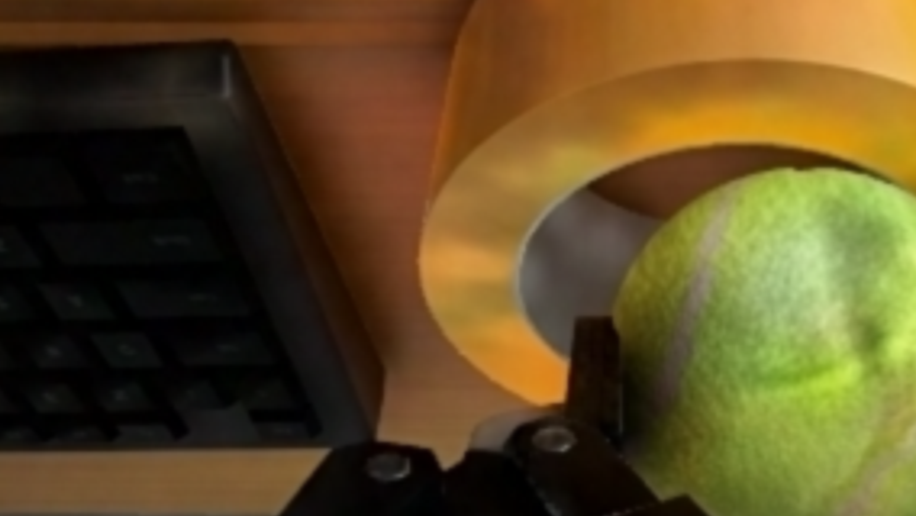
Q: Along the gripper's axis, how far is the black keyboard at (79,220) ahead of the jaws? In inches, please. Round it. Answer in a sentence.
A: In the pointing direction, the distance still to close between the jaws and the black keyboard at (79,220) is 2 inches.
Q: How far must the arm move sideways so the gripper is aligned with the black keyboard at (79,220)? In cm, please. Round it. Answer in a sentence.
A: The side offset from the fingertips to the black keyboard at (79,220) works out to 15 centimeters to the left.
